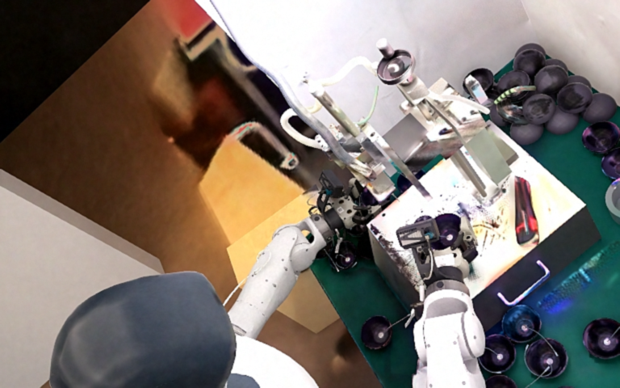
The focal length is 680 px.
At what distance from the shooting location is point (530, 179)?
1.36 m

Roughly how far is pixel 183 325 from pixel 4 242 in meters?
2.15

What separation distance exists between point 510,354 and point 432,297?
34.6cm

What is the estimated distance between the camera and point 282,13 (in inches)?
54.57

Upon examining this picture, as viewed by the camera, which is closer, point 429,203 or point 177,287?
point 177,287

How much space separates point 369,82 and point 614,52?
0.53 m

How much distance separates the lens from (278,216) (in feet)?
7.35

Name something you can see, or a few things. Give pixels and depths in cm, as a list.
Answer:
- dark purple-grey dome (541, 107): 154.5 cm
- grey hose (241, 45): 102.8 cm
- dark hollow hemisphere (537, 356): 134.9 cm
- hand wheel (391, 73): 107.3 cm

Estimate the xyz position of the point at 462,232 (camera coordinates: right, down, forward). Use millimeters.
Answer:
(276, 69, 1227)

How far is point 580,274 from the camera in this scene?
1.39 m

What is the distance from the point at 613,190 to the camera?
1.39 metres

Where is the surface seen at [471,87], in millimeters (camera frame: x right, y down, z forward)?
(274, -181, 1156)

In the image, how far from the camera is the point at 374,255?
1.58 meters

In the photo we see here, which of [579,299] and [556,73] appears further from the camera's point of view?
[556,73]

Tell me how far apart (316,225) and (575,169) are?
593mm

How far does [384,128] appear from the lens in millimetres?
1722

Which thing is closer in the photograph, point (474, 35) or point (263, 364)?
point (263, 364)

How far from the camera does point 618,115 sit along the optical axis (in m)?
1.51
